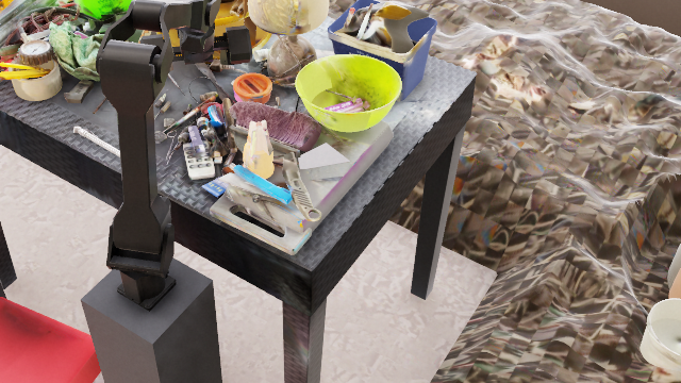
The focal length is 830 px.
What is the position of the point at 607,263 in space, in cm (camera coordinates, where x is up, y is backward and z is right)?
(-18.0, -207.4, 66.7)

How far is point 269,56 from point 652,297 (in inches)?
45.93

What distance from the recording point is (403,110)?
155.9 cm

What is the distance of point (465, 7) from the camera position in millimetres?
2681

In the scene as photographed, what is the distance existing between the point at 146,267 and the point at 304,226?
0.253 m

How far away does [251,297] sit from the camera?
2.109 m

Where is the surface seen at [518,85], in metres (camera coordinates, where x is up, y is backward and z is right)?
(0.299, -2.341, 0.504)

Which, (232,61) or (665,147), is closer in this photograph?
(232,61)

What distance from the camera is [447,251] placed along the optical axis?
7.360ft

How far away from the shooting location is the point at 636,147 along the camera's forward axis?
2239 mm

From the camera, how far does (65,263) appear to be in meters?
2.159

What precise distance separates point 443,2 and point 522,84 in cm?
49.6

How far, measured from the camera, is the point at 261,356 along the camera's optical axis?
1988mm

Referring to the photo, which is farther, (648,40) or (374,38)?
(648,40)

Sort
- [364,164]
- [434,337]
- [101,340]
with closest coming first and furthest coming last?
1. [101,340]
2. [364,164]
3. [434,337]

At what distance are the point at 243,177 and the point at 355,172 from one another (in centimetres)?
19.1

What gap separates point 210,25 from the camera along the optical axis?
49.63 inches

